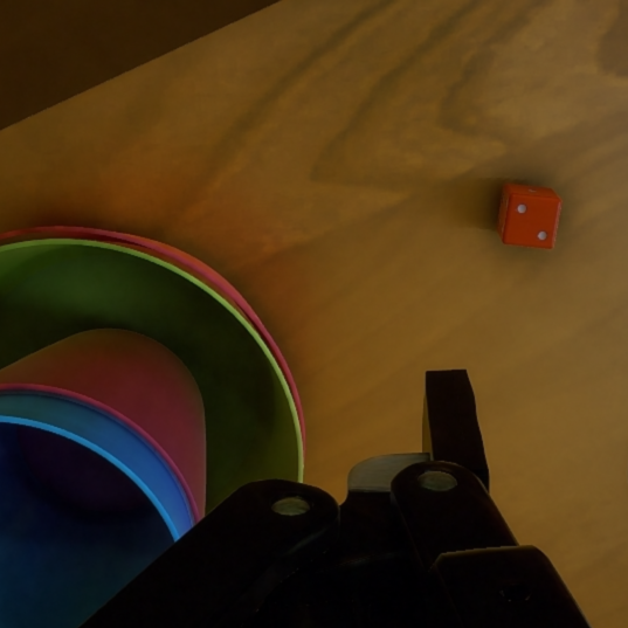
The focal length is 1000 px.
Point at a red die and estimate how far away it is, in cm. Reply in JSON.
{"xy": [530, 226], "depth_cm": 28.5}
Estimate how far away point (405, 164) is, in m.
0.29
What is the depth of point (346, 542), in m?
0.12
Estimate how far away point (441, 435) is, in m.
0.14
